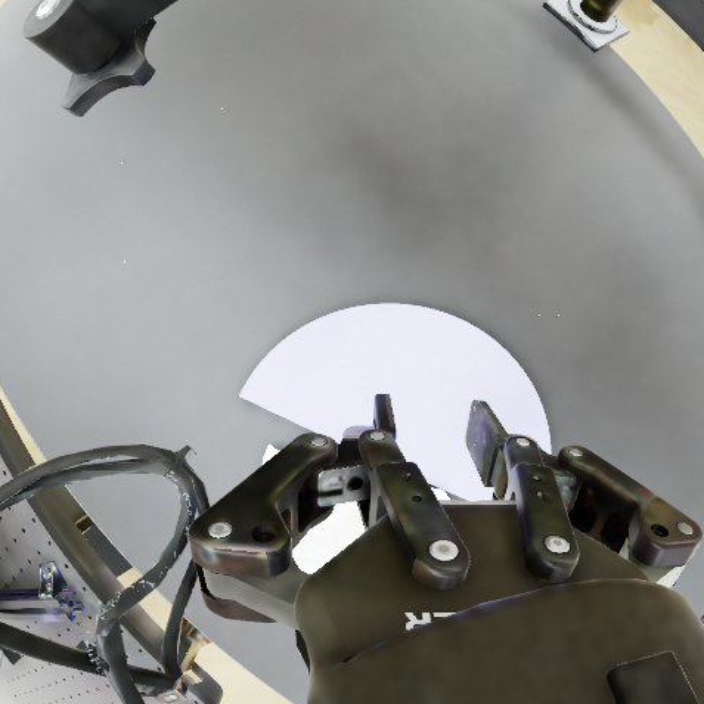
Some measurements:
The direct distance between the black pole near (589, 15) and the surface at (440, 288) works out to 32 centimeters.
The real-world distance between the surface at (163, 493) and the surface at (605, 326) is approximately 40 centimeters.
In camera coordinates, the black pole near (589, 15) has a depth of 25 centimeters.
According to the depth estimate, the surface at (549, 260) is 28 centimeters from the camera.
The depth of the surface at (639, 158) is 27 centimeters.
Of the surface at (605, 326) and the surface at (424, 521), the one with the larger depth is the surface at (605, 326).
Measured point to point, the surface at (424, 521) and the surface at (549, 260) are 27 centimeters apart.
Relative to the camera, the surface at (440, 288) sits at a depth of 29 centimeters.
